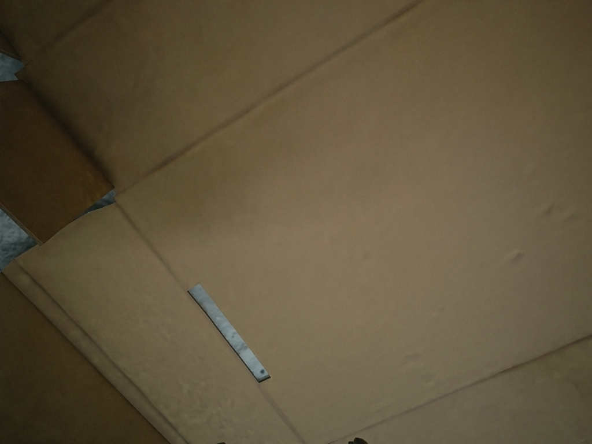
Question: distance from camera to pixel (210, 324)? I need it in centimetres.
Answer: 16.2

Question: Find the distance between pixel (291, 407) and the camera. I need it in centimetres.
Answer: 17.6

Question: Give the depth of pixel (426, 378) relative to the camera. I need it in centimetres.
Answer: 16.8

